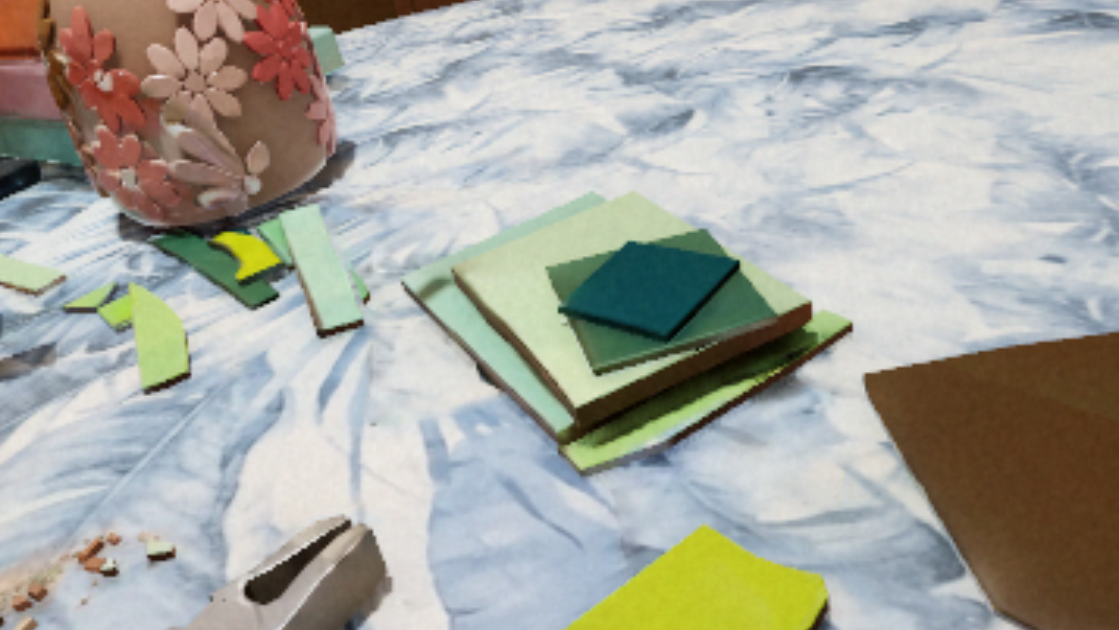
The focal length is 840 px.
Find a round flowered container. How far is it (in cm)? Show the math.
Location: (133, 1)
Endpoints: (53, 99), (303, 16)
Size in pixels = √((303 − 53)² + (99 − 16)²) = 263 px
Real size ≈ 16.0 cm
Distance from the camera = focal length × real size ÷ size in pixels = 840 × 16.0 ÷ 263 = 51.1 cm
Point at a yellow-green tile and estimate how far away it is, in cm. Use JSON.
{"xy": [700, 603], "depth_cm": 21.7}
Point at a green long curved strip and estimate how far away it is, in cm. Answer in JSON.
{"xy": [155, 349], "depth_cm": 39.4}
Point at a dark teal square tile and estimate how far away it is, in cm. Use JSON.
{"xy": [640, 271], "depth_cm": 32.5}
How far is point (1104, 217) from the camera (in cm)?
34.9
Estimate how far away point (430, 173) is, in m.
0.546
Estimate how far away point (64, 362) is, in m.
0.414
